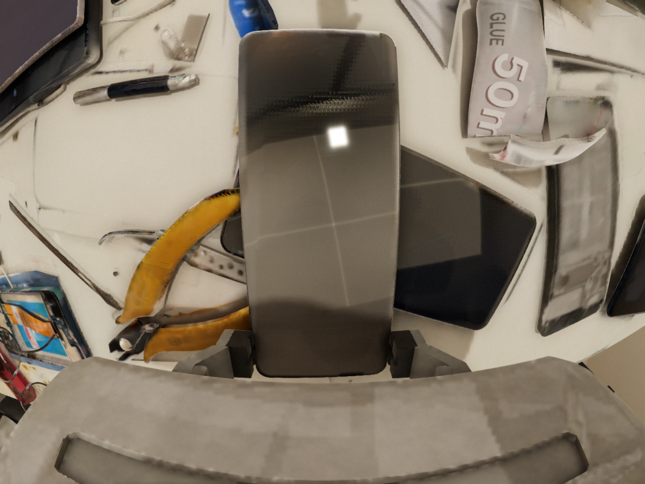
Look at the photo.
forward gap from the fingertips along the tool axis to the yellow handled cutters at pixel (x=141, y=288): 0.7 cm
L/R offset from the fingertips to the white cable at pixel (x=147, y=12): 9.3 cm to the left
L/R offset from the fingertips to the yellow handled cutters: 9.8 cm to the left
the white cable at pixel (x=147, y=12) distance from viewpoint: 10.7 cm
